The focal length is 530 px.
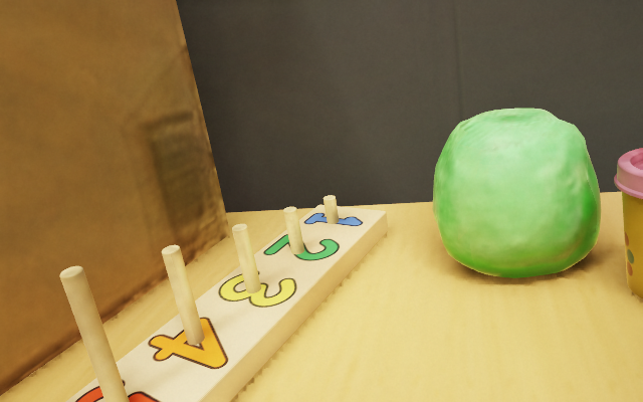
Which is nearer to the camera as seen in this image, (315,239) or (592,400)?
(592,400)

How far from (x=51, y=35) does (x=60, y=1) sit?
0.017 metres

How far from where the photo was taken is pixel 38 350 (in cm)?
24.0

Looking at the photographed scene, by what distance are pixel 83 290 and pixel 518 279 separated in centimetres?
18.9

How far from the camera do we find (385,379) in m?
0.201

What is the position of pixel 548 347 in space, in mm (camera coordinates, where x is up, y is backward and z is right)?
(-56, -204, 87)

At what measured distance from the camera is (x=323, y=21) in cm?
37.5

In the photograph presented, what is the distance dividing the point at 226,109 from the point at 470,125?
22.2cm

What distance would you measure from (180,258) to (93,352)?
0.046 metres

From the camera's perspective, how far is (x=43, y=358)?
24.3cm

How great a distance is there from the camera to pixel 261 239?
34.6cm

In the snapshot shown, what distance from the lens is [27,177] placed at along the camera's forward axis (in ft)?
0.757

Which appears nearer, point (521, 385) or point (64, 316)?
point (521, 385)

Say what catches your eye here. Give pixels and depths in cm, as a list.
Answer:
- wooden peg board (242, 310): 23.7 cm
- green ball (518, 216): 22.9 cm

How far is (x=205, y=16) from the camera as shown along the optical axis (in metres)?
0.393

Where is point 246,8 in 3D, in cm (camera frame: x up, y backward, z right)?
(13.9, -38.4, -5.4)

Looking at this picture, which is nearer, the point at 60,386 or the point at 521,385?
the point at 521,385

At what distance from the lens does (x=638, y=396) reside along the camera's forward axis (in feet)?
0.572
